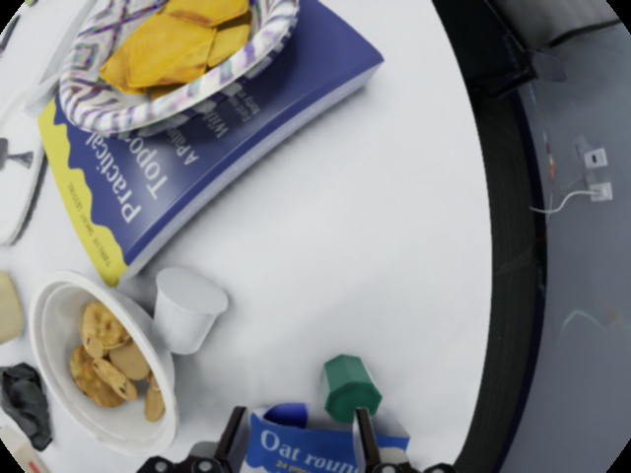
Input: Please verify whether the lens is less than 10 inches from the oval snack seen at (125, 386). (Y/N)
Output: Y
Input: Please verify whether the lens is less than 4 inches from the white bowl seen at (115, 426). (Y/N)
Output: N
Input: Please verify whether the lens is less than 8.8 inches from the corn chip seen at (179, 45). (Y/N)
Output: Y
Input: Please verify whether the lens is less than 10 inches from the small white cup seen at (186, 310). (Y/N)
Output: Y
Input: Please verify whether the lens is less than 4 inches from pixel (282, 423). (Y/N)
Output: N
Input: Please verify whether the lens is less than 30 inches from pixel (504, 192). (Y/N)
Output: N
